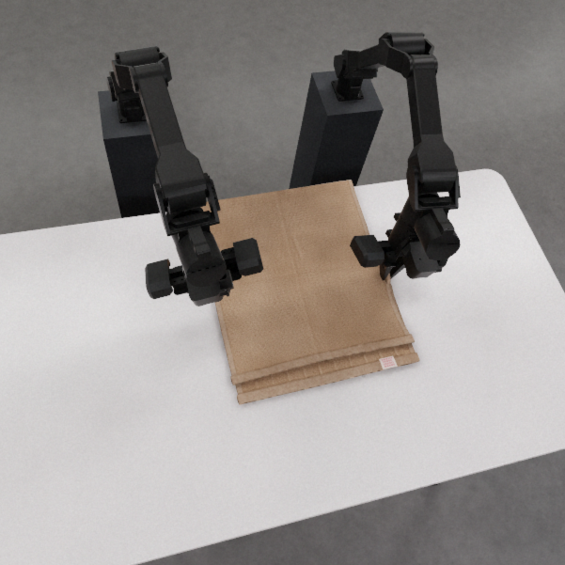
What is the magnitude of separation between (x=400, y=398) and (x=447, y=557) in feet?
2.961

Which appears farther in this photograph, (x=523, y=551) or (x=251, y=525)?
(x=523, y=551)

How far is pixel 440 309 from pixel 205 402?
473 millimetres

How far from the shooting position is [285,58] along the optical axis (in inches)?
98.05

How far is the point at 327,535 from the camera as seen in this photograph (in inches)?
65.76

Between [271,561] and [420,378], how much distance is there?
86.5 cm

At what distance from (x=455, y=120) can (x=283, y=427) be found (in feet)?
6.189

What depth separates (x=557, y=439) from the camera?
40.25 inches

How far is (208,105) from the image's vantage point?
2.318 m

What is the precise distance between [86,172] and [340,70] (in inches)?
47.38

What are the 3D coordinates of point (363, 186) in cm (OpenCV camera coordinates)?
(17.4, -20.7, 122.8)

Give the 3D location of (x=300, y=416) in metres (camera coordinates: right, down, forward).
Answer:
(0.031, 0.223, 0.993)

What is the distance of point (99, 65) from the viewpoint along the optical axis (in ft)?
7.702

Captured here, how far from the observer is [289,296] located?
1.082 meters

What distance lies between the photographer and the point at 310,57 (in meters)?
2.512

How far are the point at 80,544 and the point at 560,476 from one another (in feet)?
4.921

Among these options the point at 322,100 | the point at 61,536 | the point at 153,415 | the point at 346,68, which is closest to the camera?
the point at 61,536

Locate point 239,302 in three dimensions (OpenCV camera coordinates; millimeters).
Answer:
(-78, 34, 1064)

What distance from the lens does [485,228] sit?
1.212 m

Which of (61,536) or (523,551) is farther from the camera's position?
(523,551)

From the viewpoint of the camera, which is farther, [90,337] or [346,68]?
[346,68]

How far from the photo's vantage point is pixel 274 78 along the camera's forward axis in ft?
7.969

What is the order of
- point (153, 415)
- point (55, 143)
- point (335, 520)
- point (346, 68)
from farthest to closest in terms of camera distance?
point (55, 143)
point (335, 520)
point (346, 68)
point (153, 415)
